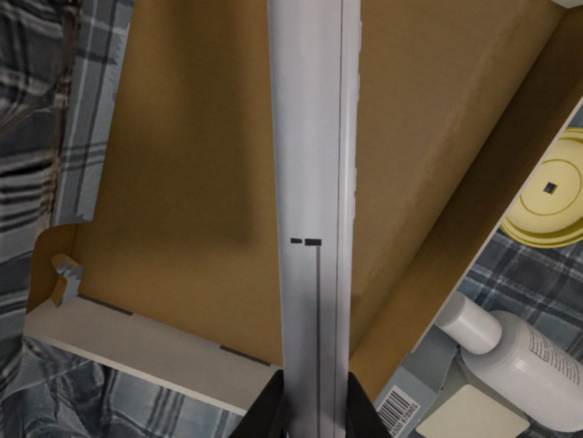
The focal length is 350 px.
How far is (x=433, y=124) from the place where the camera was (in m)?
0.170

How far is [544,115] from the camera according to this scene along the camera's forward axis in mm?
138

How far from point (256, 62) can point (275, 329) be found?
151mm

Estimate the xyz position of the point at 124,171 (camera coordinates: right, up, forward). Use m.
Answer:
(-0.090, 0.026, 0.186)

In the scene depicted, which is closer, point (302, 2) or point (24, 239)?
point (302, 2)

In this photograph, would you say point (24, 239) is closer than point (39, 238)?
Yes

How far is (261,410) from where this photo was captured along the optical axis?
7.8cm

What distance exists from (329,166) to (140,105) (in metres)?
0.147

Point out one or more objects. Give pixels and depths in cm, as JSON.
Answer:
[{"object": "long white case", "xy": [303, 179], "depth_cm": 6.5}, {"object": "white lotion bottle", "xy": [557, 397], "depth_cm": 17.0}]

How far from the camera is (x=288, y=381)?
0.086 metres

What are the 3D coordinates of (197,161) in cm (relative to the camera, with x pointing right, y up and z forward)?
(-5.0, 3.0, 18.4)

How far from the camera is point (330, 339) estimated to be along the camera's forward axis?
0.077 metres

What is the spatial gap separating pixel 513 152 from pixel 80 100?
0.185 meters

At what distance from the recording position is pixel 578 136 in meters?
0.162

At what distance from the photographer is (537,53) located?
155 millimetres

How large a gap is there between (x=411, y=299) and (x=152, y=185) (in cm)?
15.1

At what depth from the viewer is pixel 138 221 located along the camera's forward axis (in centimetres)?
19.7

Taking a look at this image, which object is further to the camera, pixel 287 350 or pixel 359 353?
pixel 359 353
